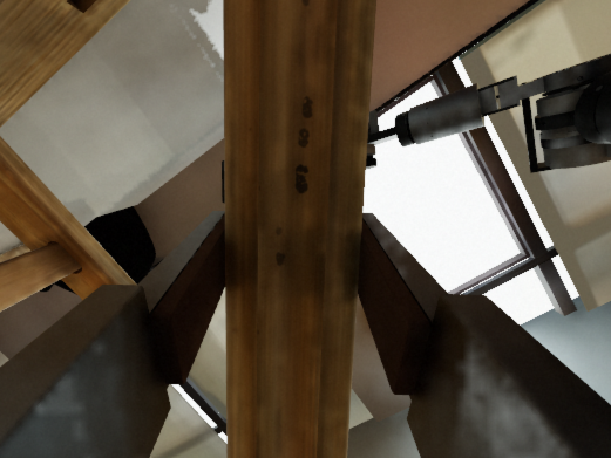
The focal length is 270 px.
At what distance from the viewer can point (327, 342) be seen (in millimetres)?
72

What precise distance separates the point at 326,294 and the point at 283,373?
0.079 ft

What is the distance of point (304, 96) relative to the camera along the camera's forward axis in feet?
0.202

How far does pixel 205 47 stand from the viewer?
0.317 m

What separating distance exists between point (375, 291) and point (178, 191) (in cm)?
179.6

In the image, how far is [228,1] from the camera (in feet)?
0.193

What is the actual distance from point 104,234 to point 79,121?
4.972ft

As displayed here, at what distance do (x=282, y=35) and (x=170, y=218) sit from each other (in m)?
1.837

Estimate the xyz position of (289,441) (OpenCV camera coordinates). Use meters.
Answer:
(-0.005, 0.058, 0.075)

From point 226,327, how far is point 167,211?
1822 mm

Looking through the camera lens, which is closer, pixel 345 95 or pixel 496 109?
pixel 345 95

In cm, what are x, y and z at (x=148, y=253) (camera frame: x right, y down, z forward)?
(-103.3, 16.1, 167.0)

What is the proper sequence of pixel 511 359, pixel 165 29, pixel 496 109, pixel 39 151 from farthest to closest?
pixel 496 109 → pixel 39 151 → pixel 165 29 → pixel 511 359

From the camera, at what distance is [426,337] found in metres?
0.041

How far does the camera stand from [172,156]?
62.4 centimetres

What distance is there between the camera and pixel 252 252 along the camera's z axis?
0.068m

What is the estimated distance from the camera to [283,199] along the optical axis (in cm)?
6.5

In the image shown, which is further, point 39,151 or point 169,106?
point 169,106

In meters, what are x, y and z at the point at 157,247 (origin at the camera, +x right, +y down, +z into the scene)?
(-0.997, 0.126, 1.718)

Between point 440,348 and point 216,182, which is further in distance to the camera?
point 216,182

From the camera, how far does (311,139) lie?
63 mm

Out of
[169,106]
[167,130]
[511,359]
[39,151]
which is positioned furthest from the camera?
[167,130]

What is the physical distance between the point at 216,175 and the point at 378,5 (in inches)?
49.58
